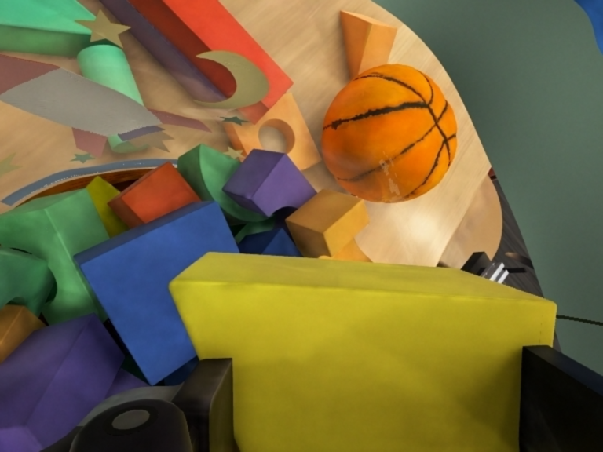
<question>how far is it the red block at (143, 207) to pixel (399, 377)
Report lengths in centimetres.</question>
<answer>18.7 centimetres</answer>
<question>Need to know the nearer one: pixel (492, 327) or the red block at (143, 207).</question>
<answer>Pixel (492, 327)</answer>
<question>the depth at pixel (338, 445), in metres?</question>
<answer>0.066 metres</answer>
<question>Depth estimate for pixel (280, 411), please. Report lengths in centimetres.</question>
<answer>6.4 centimetres</answer>
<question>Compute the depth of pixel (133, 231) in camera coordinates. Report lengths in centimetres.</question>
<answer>19.7 centimetres</answer>
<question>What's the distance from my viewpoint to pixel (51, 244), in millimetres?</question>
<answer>189 millimetres</answer>
